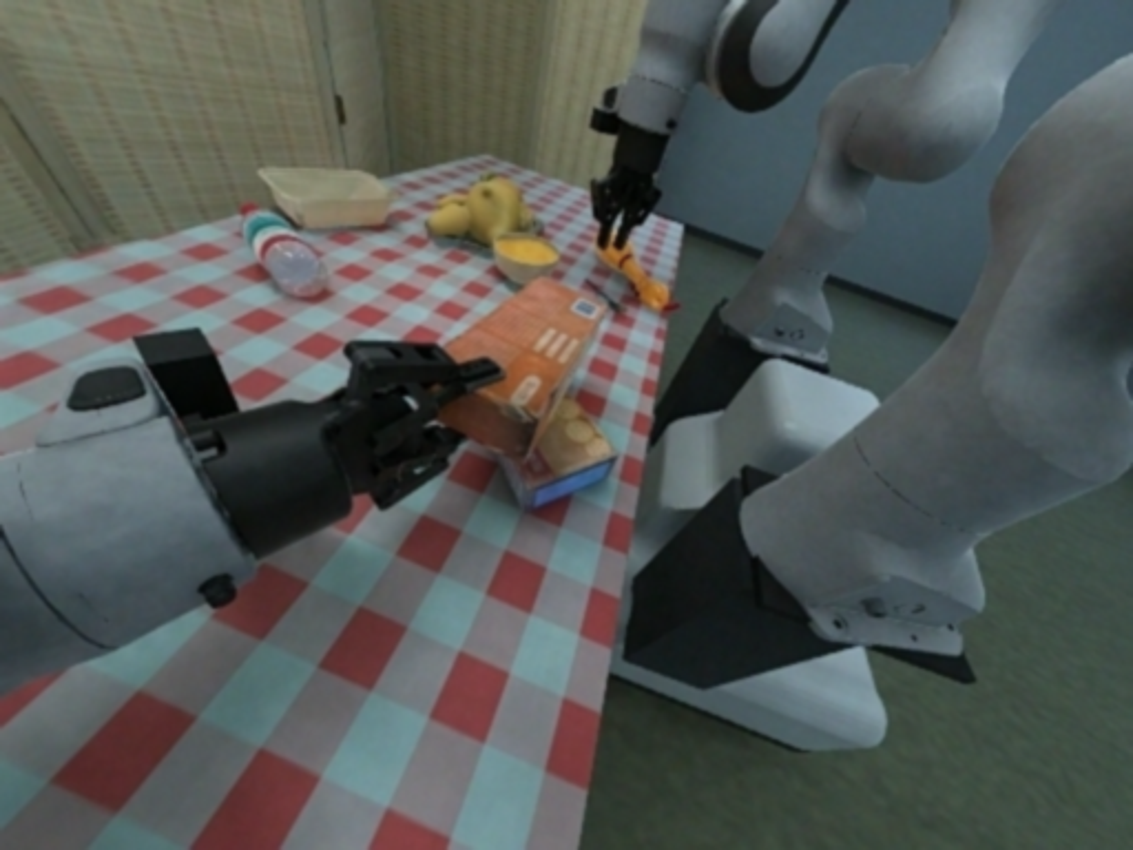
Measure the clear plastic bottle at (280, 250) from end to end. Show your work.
Actual size ≈ 14.6 cm
Edges: (249, 212), (317, 294)
Apparent size = √((317 - 249)² + (294 - 212)²) = 107 px
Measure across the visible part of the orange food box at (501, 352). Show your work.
Actual size ≈ 9.6 cm
Edges: (465, 332), (566, 389)
Apparent size = √((566 - 465)² + (389 - 332)²) = 116 px
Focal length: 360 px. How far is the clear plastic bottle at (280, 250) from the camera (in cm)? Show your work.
Depth = focal length × actual size / apparent size = 360 × 14.6 / 107 = 49.1 cm
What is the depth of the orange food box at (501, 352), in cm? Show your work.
Depth = focal length × actual size / apparent size = 360 × 9.6 / 116 = 29.8 cm
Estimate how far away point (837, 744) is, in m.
0.659
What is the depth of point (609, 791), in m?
0.756
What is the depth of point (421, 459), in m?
0.251
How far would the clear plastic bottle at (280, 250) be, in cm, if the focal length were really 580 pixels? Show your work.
Depth = focal length × actual size / apparent size = 580 × 14.6 / 107 = 79.1 cm
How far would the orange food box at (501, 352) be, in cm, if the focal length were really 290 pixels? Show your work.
Depth = focal length × actual size / apparent size = 290 × 9.6 / 116 = 24.0 cm
